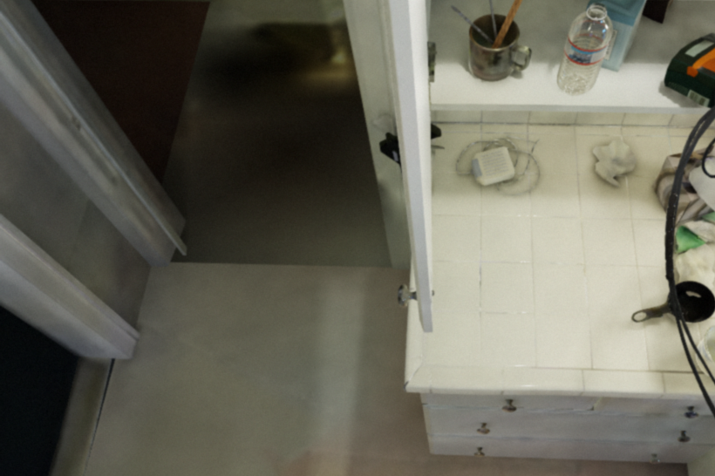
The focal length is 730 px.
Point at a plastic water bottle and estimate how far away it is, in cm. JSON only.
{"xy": [581, 69], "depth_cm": 112.5}
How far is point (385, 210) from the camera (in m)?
2.156
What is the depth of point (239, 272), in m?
2.534
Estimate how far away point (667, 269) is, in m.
0.856
